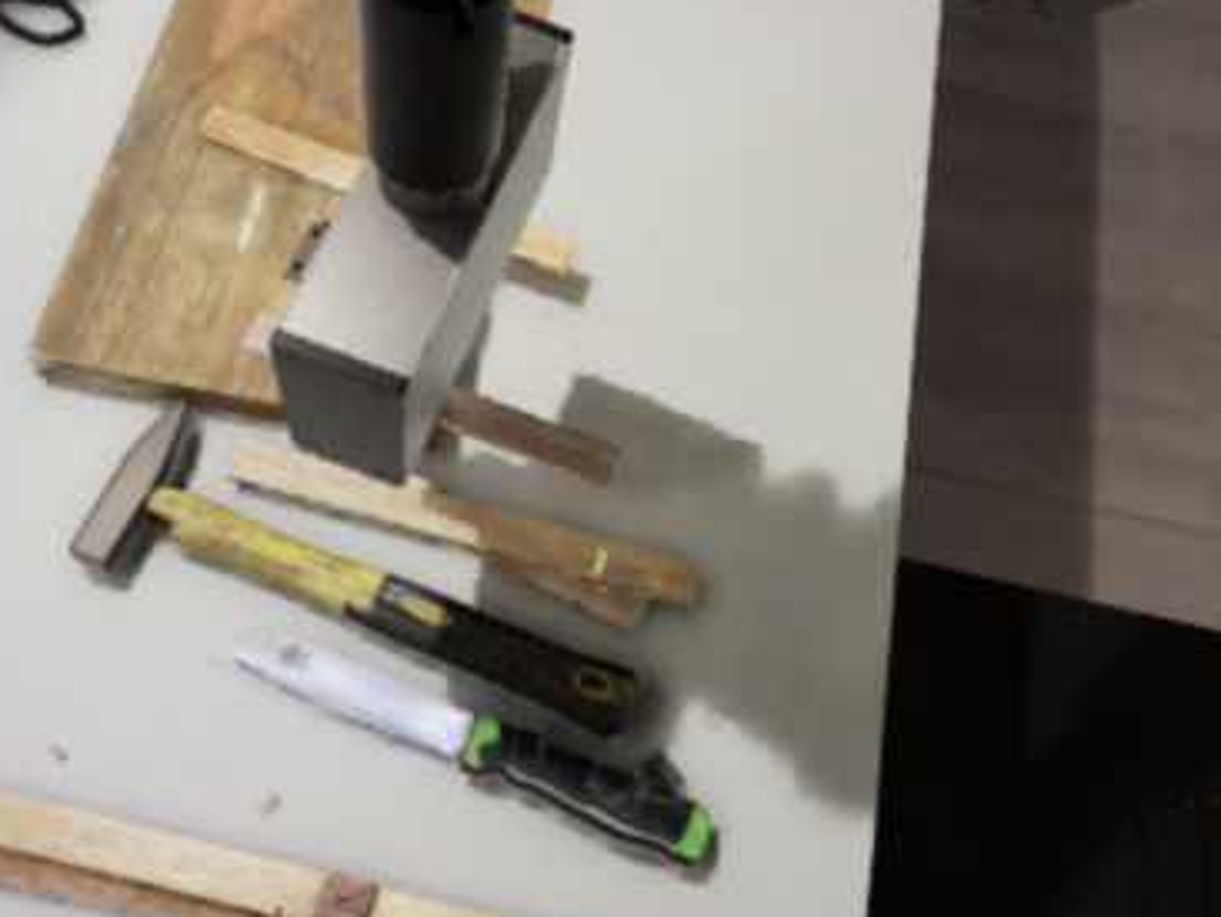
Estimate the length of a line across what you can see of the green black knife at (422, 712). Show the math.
True span ≈ 22.4 cm
Endpoints: (244, 643), (709, 824)
Span in the image = sqrt((709 - 244)^2 + (824 - 643)^2) = 499 px
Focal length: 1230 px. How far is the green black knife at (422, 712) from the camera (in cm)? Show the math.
Distance from the camera = focal length * true span / span in the image = 1230 * 22.4 / 499 = 55.2 cm
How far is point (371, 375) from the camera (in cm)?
37.3
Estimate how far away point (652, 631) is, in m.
0.599
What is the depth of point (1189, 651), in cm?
106.2
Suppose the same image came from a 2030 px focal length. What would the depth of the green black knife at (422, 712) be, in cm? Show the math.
Distance from the camera = focal length * true span / span in the image = 2030 * 22.4 / 499 = 91.1 cm
